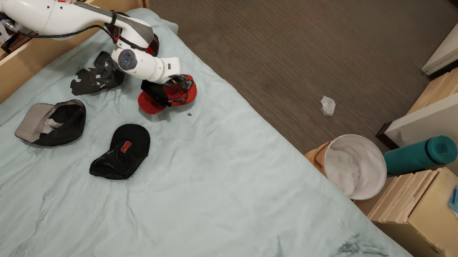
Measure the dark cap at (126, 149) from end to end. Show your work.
True size ≈ 25.9 cm
Edge pixels: (105, 178), (143, 127)
Size in the image = √((143 - 105)² + (178 - 127)²) = 64 px
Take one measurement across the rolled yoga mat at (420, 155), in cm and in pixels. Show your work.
True size ≈ 16.7 cm
Edge pixels: (417, 142), (423, 168)
Size in the image = √((423 - 417)² + (168 - 142)²) = 27 px
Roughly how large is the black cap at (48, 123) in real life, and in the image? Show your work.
True size ≈ 26.9 cm
Edge pixels: (18, 127), (85, 120)
Size in the image = √((85 - 18)² + (127 - 120)²) = 67 px
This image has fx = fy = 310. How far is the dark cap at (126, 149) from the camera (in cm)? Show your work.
Distance = focal length · true size / size in the image = 310 · 25.9 / 64 = 125.5 cm
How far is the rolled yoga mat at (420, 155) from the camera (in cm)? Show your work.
Distance = focal length · true size / size in the image = 310 · 16.7 / 27 = 191.7 cm
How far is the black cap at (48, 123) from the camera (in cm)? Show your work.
Distance = focal length · true size / size in the image = 310 · 26.9 / 67 = 124.5 cm
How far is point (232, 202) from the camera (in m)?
1.325
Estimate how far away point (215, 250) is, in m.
1.256
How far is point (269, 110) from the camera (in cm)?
232.9
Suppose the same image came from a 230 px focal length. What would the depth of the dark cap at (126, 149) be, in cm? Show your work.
Distance = focal length · true size / size in the image = 230 · 25.9 / 64 = 93.1 cm
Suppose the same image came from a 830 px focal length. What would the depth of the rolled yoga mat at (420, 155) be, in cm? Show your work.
Distance = focal length · true size / size in the image = 830 · 16.7 / 27 = 513.4 cm
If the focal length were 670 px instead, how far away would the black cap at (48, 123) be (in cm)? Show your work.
Distance = focal length · true size / size in the image = 670 · 26.9 / 67 = 269.0 cm
